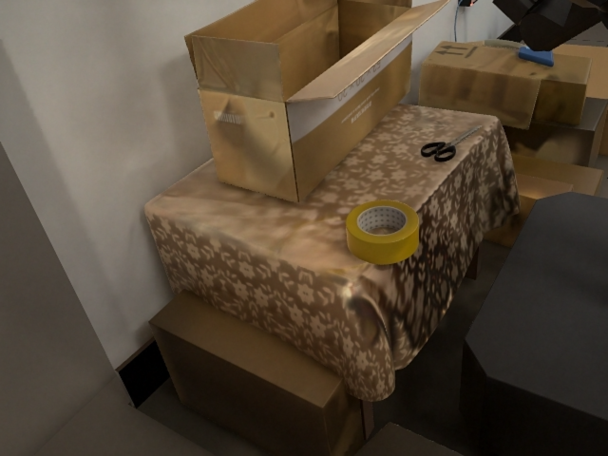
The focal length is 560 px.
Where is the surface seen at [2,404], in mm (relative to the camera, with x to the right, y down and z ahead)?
(-720, 421, 1341)

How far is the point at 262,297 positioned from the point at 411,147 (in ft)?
1.461

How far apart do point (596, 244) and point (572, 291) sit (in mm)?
160

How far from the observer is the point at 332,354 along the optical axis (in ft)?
3.070

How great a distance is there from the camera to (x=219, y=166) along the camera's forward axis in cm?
112.6

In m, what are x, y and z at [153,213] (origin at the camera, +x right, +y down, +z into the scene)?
(-0.296, -0.029, 1.105)

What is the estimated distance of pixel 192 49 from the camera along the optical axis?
1007mm

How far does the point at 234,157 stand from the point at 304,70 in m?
0.373

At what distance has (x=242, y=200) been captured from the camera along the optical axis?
1.089m

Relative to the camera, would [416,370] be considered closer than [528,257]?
No

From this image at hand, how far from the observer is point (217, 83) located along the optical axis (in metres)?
1.002

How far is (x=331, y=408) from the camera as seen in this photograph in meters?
0.936

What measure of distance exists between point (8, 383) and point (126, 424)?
0.373 meters

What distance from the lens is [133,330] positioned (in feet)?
3.998

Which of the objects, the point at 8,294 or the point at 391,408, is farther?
the point at 8,294

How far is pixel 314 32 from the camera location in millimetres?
1328

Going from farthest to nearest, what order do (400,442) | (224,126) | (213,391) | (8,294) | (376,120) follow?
(8,294)
(376,120)
(213,391)
(224,126)
(400,442)

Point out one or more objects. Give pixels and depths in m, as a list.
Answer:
- brown cardboard box [318,85]: 0.956 m
- black handled scissors [434,144]: 1.156 m
- parcel [275,374]: 0.973 m
